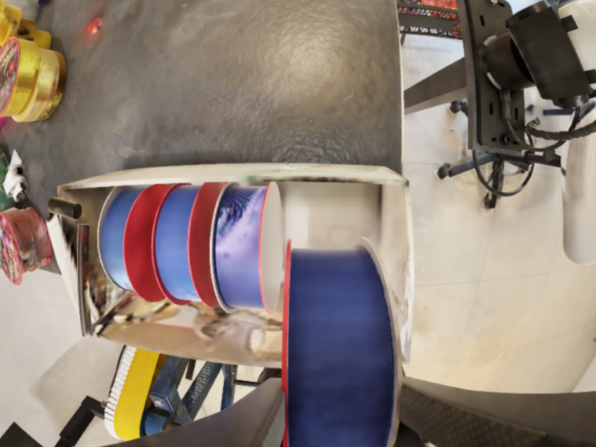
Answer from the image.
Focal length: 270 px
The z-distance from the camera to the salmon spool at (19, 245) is 21.8 cm.
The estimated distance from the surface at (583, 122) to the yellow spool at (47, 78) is 96.3 cm.
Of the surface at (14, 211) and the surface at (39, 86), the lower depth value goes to the surface at (39, 86).
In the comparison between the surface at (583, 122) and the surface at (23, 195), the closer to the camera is the surface at (23, 195).
